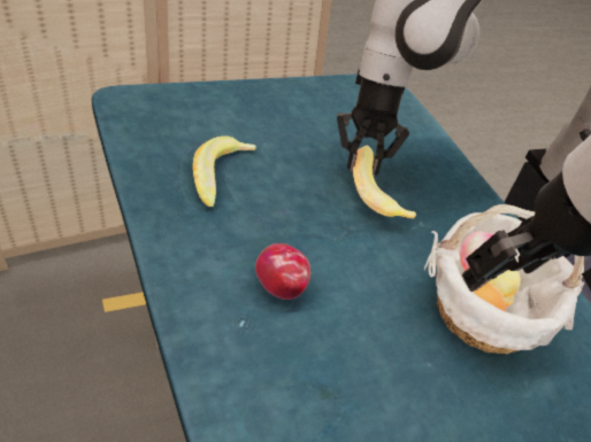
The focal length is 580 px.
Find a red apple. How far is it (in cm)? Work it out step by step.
Pixel: (274, 266)
Endpoints: (258, 254), (306, 286)
Size in pixels = √((306 − 258)² + (286 − 254)²) = 58 px
Actual size ≈ 8.5 cm
Distance from the camera = focal length × actual size ÷ size in pixels = 580 × 8.5 ÷ 58 = 85.0 cm
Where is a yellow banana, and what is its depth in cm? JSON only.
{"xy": [369, 194], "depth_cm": 101.0}
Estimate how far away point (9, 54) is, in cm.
127.3
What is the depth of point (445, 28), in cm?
82.1
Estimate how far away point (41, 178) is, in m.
1.531
